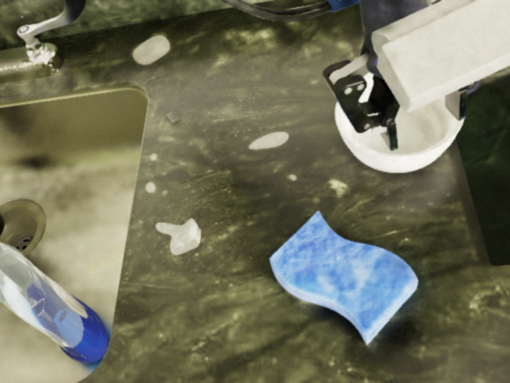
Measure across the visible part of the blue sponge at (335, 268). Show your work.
Real size: about 11.2 cm
Opposite edges: (289, 238), (397, 310)
Size in the image = sqrt((397 - 289)^2 + (310 - 238)^2) = 130 px
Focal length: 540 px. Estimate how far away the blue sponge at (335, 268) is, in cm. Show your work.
Distance from the camera = focal length * real size / size in the image = 540 * 11.2 / 130 = 46.5 cm
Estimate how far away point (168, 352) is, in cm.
48.3
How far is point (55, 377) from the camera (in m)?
0.648
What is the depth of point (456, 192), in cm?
50.9
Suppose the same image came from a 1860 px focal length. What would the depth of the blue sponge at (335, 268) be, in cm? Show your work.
Distance from the camera = focal length * real size / size in the image = 1860 * 11.2 / 130 = 160.2 cm
